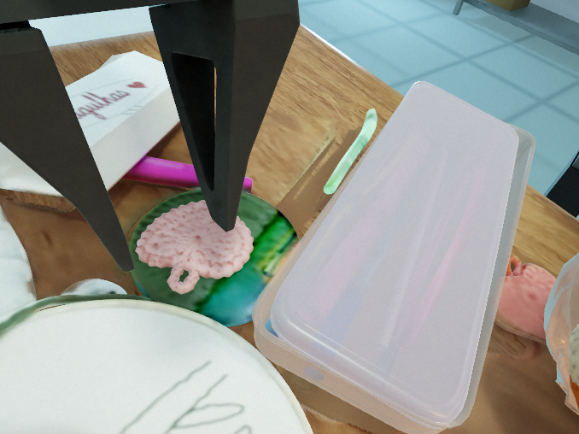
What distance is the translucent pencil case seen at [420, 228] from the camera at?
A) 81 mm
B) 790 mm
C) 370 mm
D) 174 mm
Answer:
D) 174 mm
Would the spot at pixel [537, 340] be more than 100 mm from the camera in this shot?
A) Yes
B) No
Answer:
A) Yes
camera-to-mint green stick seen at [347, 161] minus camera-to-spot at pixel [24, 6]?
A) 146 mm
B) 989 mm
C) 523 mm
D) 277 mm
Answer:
A) 146 mm
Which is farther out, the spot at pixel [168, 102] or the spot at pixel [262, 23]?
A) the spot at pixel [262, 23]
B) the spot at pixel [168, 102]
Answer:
B) the spot at pixel [168, 102]
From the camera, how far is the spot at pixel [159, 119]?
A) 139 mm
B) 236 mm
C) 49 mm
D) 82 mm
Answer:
B) 236 mm
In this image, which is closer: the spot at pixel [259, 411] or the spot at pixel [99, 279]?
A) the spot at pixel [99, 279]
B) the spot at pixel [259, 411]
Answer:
B) the spot at pixel [259, 411]
